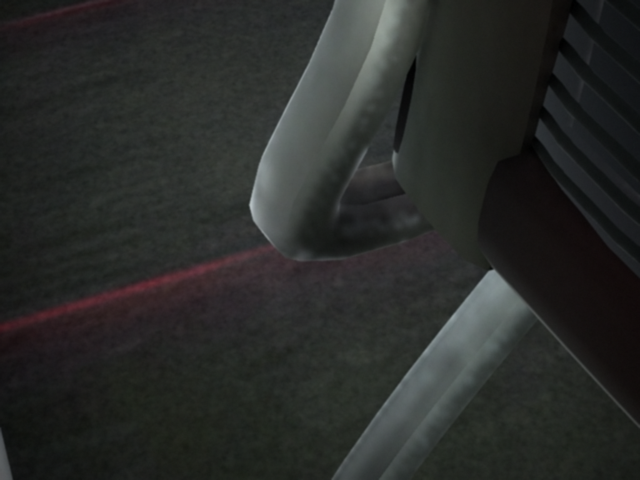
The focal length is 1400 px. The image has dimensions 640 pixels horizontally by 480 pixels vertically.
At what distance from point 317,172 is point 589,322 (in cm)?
6.9

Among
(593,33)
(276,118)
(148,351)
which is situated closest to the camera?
(593,33)

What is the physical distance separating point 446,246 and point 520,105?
66.3 centimetres

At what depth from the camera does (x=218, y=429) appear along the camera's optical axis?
2.725 ft

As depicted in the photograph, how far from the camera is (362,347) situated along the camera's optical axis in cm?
86.7

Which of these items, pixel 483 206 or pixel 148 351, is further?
pixel 148 351

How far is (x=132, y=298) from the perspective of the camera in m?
0.91

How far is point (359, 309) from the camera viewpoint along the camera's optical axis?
889 millimetres

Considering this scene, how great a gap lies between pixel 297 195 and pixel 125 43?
32.16 inches

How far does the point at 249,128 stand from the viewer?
1.01 metres

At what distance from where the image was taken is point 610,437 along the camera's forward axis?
81.0 cm

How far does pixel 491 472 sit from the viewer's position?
799mm

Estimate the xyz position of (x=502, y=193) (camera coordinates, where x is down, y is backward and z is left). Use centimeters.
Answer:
(-0.9, -27.4, -3.6)

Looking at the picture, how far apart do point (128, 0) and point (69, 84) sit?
108mm

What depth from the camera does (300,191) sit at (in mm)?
299

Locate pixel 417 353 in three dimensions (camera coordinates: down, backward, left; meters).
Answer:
(0.070, -0.861, -0.060)

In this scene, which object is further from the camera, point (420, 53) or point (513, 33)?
point (420, 53)

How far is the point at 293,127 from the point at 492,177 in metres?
0.04

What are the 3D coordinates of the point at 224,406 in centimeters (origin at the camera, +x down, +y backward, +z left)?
(10.0, -84.2, 5.7)

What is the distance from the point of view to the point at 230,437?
826mm

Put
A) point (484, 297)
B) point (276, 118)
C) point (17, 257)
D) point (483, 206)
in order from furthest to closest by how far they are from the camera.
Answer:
point (276, 118) → point (17, 257) → point (484, 297) → point (483, 206)

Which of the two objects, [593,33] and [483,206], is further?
[483,206]

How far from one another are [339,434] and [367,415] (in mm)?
21
